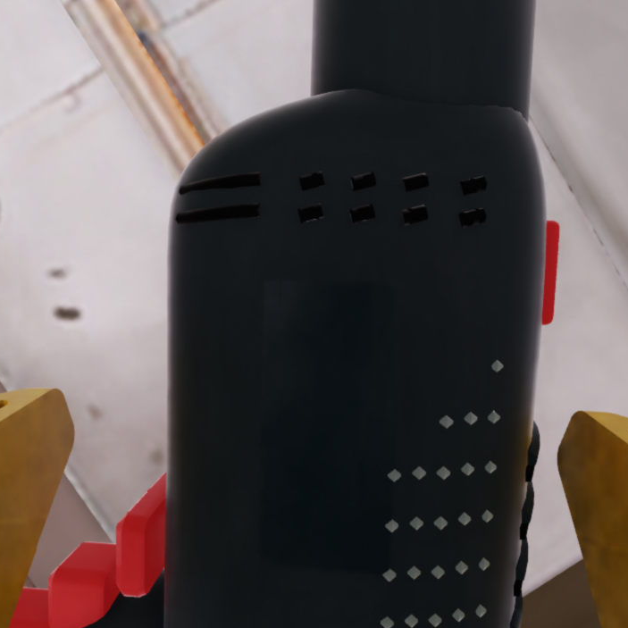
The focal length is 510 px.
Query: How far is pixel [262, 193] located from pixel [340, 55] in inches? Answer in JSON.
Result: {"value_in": 1.2}
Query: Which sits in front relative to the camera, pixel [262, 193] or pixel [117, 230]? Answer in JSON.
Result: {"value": "pixel [262, 193]"}
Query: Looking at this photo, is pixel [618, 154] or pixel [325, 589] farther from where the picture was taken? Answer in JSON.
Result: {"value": "pixel [618, 154]"}
